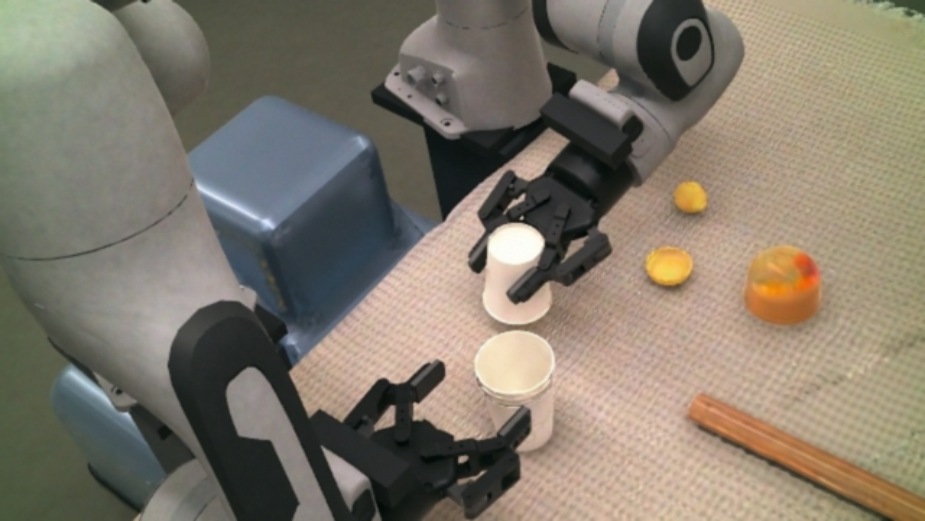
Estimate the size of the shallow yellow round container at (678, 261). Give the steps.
Real size ≈ 4.7 cm
Edge pixels: (646, 265), (692, 265)
Apparent size = 692 - 646 = 46 px
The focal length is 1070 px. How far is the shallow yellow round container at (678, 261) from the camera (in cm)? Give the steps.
Depth = focal length · real size / apparent size = 1070 · 4.7 / 46 = 109.3 cm
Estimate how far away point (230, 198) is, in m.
1.25
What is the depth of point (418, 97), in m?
1.35
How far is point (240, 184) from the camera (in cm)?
126.8
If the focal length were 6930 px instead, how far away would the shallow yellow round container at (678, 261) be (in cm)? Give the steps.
Depth = focal length · real size / apparent size = 6930 · 4.7 / 46 = 708.1 cm
